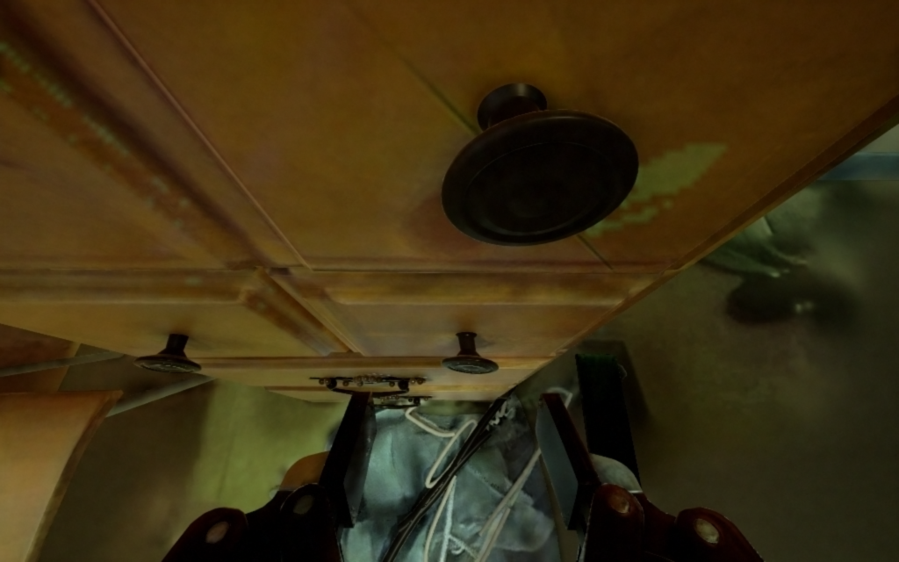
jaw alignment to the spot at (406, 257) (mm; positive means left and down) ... (18, -59)
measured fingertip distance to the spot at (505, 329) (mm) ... 68
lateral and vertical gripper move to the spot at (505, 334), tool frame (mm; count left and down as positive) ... (-32, 13)
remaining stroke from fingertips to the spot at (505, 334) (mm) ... 68
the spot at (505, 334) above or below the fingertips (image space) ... above
